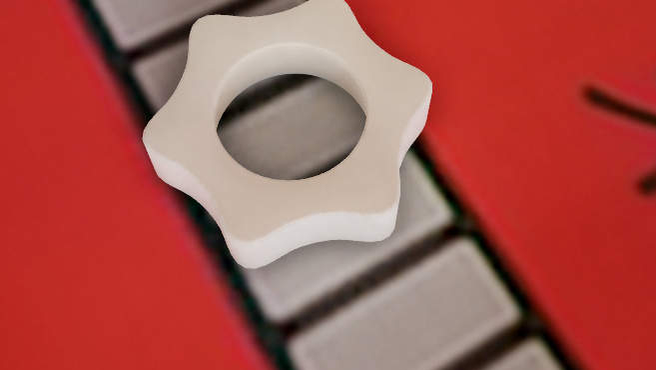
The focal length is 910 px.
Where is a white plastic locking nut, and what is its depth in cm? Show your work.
Position in the image: (239, 206)
Opposite edges: (150, 159), (431, 97)
Size in pixels = sqrt((431 - 150)^2 + (159 - 97)^2) = 288 px
Actual size: about 5.6 cm
Distance = focal length * actual size / size in pixels = 910 * 5.6 / 288 = 17.7 cm
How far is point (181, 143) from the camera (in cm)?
17.5
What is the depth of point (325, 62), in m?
0.194
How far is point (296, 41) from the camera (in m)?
0.187
